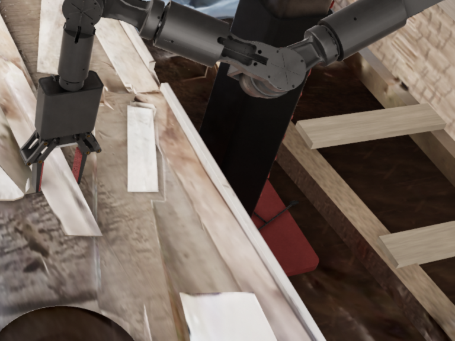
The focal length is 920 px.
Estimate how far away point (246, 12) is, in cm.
207.2
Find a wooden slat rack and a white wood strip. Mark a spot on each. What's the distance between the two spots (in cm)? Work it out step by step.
Wooden slat rack: pixel (324, 183), depth ≈ 266.5 cm
White wood strip: pixel (144, 170), depth ≈ 164.7 cm
Gap in the image plane ≈ 51.5 cm
Depth gap = 266.5 - 164.7 = 101.8 cm
Straight-line distance = sqrt(gap in the image plane^2 + depth gap^2) = sqrt(51.5^2 + 101.8^2) = 114.1 cm
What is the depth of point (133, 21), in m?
1.354
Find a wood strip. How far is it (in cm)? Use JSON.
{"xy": [12, 104], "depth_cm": 167.3}
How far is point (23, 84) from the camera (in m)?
1.715
